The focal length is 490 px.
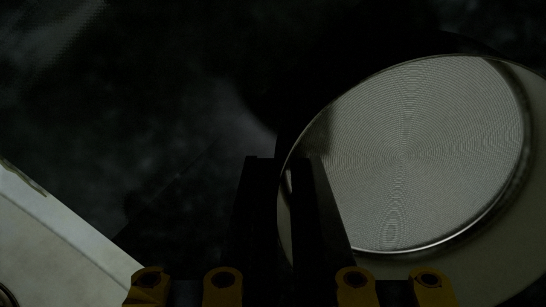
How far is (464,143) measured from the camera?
213 mm

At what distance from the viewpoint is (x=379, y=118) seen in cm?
20.6

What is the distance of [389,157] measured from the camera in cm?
21.5

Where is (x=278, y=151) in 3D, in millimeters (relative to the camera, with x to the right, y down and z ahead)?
(2, -1, 189)

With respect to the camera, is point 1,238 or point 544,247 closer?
point 544,247

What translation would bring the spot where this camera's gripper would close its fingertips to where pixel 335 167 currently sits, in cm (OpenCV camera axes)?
(2.4, -0.5, 2.3)

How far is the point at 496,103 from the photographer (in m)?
0.205

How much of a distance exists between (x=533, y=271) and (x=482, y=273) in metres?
0.023

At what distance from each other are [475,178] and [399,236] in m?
0.045

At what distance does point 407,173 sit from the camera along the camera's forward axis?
0.219m

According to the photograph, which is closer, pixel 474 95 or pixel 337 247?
pixel 337 247

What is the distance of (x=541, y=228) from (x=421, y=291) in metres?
0.112

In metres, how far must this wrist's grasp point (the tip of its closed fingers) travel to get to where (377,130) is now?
0.049

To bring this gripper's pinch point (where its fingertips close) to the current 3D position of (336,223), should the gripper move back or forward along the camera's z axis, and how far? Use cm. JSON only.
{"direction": "back", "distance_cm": 4.4}

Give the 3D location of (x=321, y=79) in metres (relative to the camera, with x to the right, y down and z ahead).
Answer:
(0.018, -0.028, 0.181)

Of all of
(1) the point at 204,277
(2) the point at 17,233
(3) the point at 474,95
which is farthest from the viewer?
(2) the point at 17,233

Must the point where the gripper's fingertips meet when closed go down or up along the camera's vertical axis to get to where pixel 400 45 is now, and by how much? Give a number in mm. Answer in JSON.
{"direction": "up", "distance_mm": 49}

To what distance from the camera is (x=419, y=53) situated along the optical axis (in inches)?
6.16

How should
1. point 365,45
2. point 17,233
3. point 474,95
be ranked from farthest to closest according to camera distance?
1. point 17,233
2. point 474,95
3. point 365,45

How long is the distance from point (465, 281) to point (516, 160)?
5.9 cm

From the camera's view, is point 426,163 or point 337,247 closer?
point 337,247

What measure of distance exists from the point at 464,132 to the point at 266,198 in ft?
0.328

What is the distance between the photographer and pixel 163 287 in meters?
0.118

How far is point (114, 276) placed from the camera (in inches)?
13.20

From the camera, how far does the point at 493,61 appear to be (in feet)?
0.643

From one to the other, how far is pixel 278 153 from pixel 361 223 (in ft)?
0.221

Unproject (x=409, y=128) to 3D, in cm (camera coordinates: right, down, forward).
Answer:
(5.9, -1.1, 20.9)
